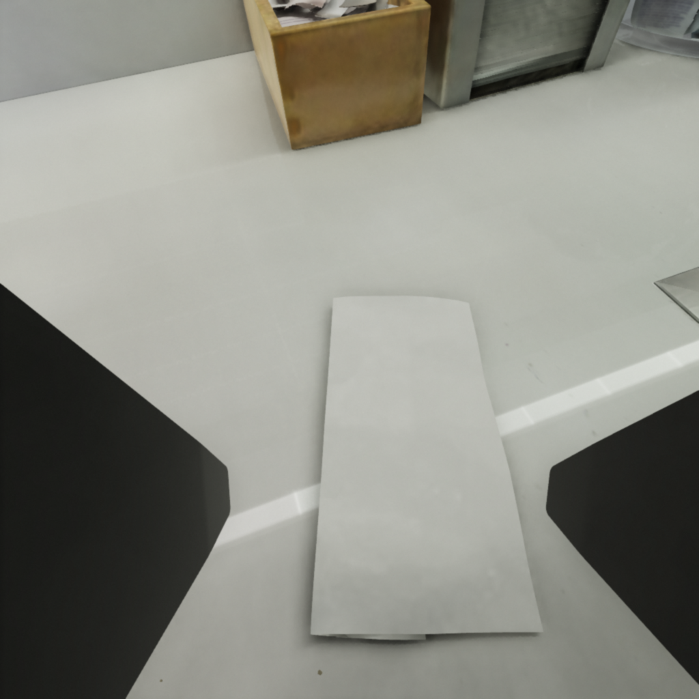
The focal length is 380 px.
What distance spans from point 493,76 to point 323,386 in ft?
0.845

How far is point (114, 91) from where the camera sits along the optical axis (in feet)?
1.037

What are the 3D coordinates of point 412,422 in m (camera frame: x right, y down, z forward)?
(0.022, 0.026, 0.133)

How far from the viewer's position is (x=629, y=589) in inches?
2.51

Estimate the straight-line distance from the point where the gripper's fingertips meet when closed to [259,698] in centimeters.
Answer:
6.9

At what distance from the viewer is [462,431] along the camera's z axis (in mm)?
132

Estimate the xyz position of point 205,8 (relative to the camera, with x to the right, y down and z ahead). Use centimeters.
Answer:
(-11.8, -28.0, 31.3)

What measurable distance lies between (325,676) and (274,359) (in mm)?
104

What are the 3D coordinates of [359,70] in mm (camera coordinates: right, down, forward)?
(6, -162, 222)

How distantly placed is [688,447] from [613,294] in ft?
0.455

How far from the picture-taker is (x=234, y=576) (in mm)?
116

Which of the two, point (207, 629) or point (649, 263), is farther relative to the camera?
point (649, 263)

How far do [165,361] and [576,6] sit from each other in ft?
1.098

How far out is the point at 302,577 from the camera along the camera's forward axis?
11.5 cm

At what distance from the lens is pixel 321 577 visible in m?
0.109

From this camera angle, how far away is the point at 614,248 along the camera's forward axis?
0.601 feet

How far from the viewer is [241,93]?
29.9 centimetres

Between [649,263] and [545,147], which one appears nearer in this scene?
[649,263]

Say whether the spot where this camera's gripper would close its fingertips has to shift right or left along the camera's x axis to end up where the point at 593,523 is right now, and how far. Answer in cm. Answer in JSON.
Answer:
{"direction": "right", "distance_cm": 3.7}

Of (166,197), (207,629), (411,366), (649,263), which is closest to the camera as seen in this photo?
(207,629)

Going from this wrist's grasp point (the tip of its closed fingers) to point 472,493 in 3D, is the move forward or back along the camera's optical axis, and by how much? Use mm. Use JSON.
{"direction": "forward", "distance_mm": 33}

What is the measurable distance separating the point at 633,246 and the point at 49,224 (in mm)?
311

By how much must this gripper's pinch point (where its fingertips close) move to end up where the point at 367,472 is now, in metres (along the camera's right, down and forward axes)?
(-0.003, 0.009, 0.037)

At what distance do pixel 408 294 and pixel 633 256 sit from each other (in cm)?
10.8

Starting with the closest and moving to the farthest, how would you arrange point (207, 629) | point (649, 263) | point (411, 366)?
1. point (207, 629)
2. point (411, 366)
3. point (649, 263)

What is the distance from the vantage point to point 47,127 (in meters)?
0.287

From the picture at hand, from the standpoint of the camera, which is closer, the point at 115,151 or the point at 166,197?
the point at 166,197
